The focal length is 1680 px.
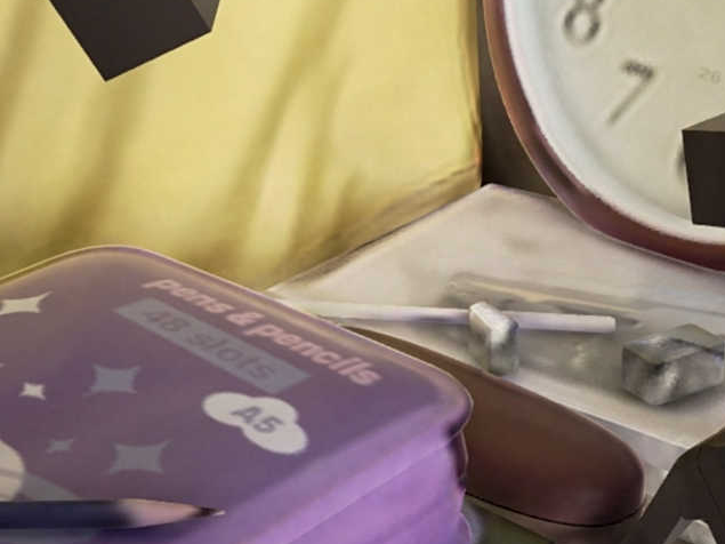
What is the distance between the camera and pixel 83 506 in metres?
0.412

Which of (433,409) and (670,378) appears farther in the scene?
(670,378)

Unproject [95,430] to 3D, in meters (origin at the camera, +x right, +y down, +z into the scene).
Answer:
(-0.071, 0.042, 0.454)

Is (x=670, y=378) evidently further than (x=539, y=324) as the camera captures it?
No

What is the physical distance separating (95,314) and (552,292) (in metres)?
0.203

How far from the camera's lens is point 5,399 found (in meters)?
0.466

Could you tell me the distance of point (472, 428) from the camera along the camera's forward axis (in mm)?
531

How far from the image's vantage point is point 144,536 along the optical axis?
0.412 metres

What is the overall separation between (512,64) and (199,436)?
0.324 meters

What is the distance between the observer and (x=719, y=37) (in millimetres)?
671

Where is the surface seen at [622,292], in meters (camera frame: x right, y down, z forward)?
(0.100, 0.008, 0.640)

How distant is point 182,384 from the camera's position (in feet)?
1.556

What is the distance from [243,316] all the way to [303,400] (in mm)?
57

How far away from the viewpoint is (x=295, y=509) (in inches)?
16.79

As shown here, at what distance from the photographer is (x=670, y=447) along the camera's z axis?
53.3cm

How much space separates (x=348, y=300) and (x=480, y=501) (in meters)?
0.145

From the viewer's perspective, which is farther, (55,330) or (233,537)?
(55,330)
